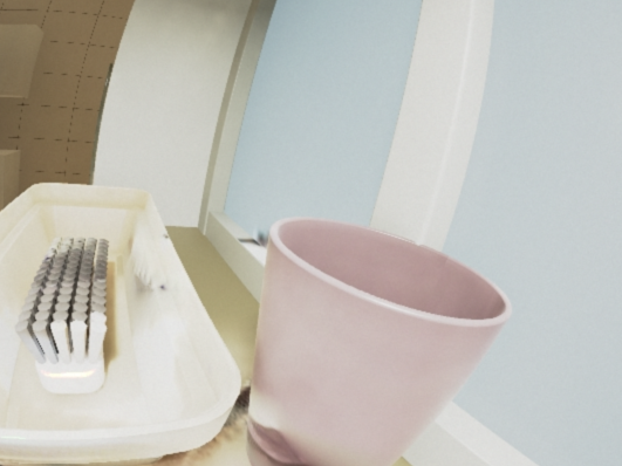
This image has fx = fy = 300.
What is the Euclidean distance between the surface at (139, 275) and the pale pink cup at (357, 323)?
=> 139 millimeters.
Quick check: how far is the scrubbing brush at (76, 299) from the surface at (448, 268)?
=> 142 millimeters.
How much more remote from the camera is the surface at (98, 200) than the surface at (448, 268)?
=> 103 millimeters.
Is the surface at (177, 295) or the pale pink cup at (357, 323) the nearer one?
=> The pale pink cup at (357, 323).
